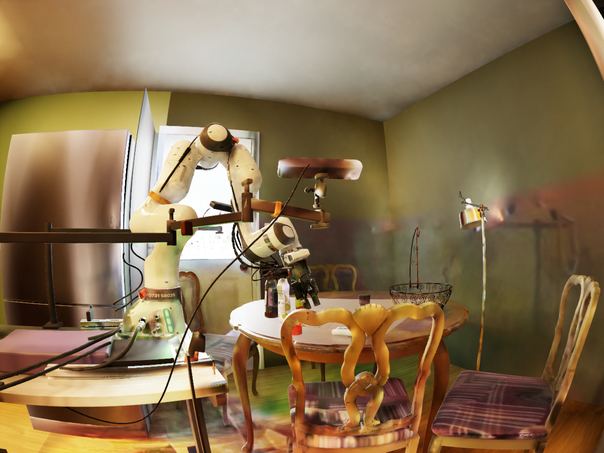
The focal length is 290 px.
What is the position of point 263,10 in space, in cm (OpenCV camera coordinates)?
(-22.7, -127.4, 136.5)

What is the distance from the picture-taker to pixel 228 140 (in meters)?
0.905

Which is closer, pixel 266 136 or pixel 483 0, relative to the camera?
pixel 483 0

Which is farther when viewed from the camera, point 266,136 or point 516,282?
point 266,136

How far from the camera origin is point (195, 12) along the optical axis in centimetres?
130.8

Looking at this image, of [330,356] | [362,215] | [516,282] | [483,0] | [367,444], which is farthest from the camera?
[362,215]

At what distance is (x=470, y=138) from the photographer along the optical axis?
1966 mm

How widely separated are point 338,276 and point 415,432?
1.933 m

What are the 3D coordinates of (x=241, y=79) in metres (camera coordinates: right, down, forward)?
(-0.496, -1.211, 2.137)

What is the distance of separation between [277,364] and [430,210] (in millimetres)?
1942

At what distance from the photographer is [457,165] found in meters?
2.117

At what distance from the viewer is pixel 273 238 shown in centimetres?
94.2

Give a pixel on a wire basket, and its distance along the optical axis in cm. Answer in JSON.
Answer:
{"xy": [415, 293], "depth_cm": 110.7}

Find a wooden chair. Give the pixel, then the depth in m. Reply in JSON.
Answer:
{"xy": [388, 416], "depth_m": 0.826}

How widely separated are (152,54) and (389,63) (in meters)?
1.775

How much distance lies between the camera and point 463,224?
1.788 meters

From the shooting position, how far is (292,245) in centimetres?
102.1

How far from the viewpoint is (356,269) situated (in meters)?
2.746

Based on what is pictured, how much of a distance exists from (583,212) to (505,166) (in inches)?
26.98

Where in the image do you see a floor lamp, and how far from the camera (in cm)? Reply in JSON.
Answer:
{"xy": [477, 218], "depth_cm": 171.0}
